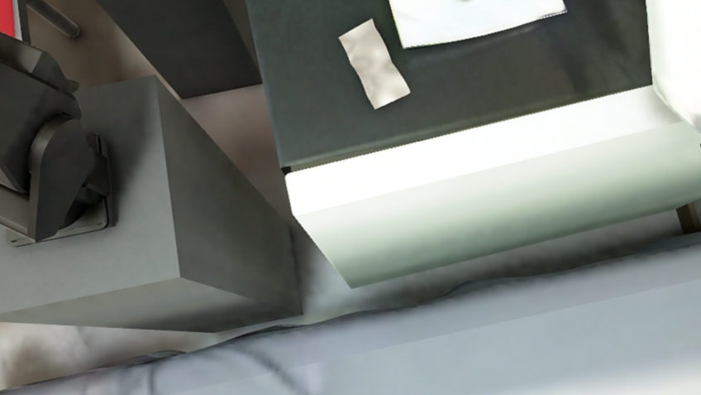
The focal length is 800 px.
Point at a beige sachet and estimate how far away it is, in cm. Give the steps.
Location: (369, 40)
Edge pixels: (354, 28), (392, 100)
Apparent size = √((392 − 354)² + (100 − 28)²) = 81 px
Real size ≈ 5.8 cm
Depth = focal length × real size ÷ apparent size = 800 × 5.8 ÷ 81 = 57.3 cm
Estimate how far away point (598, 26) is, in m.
0.549
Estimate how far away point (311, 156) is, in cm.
53.2
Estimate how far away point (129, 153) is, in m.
0.541
